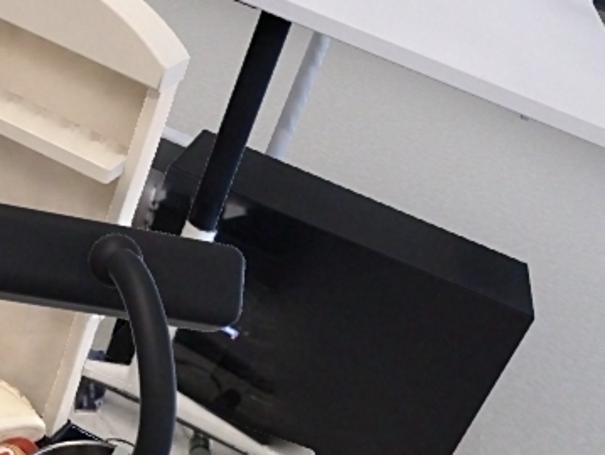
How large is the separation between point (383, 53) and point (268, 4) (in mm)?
160

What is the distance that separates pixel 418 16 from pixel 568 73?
23.2 centimetres

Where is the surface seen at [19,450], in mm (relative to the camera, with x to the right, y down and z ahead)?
(-206, 162, 687)

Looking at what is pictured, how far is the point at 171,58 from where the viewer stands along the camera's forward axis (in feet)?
2.09

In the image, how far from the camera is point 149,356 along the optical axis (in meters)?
0.27

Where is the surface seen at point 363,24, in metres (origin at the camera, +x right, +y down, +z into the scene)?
(0.075, -0.261, 1.324)

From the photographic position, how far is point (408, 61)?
130.7 centimetres

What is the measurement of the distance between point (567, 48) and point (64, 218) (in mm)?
1503

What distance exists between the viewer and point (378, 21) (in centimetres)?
137.4

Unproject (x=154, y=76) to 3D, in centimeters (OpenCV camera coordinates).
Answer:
(-9.5, -9.6, 62.7)

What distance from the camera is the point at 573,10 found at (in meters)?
2.09

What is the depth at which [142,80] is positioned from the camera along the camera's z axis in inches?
24.79

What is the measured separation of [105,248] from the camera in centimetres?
29.7

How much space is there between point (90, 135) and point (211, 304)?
0.39 m

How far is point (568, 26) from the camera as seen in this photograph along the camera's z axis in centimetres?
189.9

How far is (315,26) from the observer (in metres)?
1.31

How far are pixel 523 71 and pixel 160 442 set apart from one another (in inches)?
48.07
